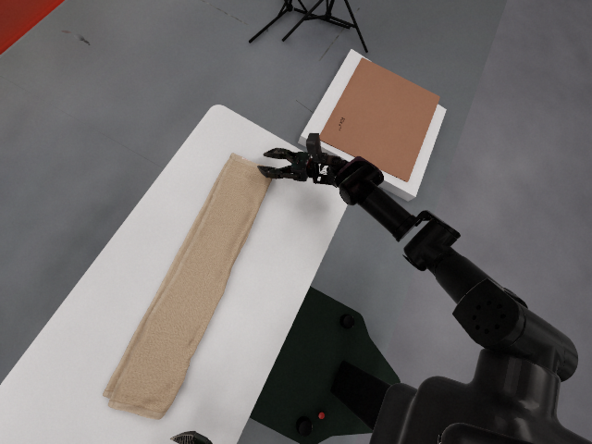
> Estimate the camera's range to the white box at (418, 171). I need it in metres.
~1.99 meters.
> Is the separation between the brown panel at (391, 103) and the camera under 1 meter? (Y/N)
N.
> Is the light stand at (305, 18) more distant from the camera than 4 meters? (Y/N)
N.
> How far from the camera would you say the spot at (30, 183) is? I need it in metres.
~1.57 meters.
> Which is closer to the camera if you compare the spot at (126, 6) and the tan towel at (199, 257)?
The tan towel at (199, 257).
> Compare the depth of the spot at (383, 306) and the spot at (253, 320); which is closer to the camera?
The spot at (253, 320).
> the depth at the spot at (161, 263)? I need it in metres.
~0.86 meters.
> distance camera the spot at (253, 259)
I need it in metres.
~0.92 meters.
